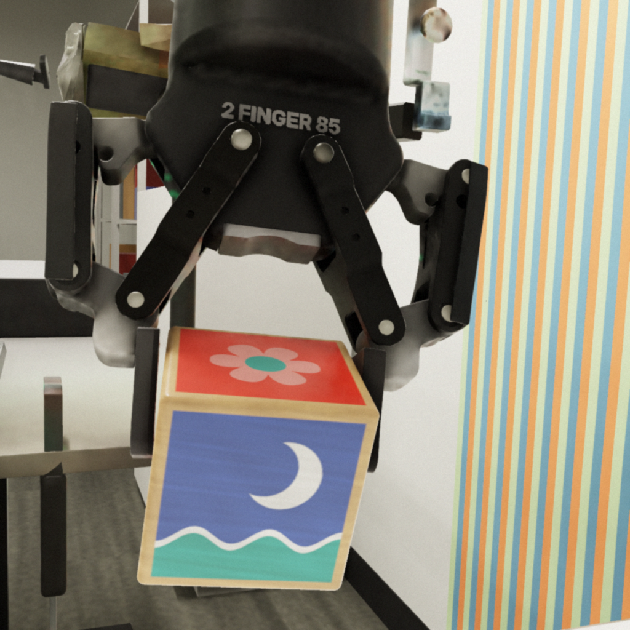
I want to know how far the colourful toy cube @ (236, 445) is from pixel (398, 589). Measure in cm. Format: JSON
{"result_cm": 175.9}
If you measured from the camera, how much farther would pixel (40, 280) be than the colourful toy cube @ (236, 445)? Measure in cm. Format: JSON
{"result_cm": 95.8}
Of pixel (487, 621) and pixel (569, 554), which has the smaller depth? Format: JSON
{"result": "pixel (569, 554)"}
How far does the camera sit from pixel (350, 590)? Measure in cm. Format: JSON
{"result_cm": 207.8}
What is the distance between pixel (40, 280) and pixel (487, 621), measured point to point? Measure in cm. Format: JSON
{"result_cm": 90.7}
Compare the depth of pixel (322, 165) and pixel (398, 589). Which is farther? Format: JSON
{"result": "pixel (398, 589)"}
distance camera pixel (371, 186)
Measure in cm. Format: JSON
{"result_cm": 25.1}
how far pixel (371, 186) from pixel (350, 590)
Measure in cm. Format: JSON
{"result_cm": 198.4}
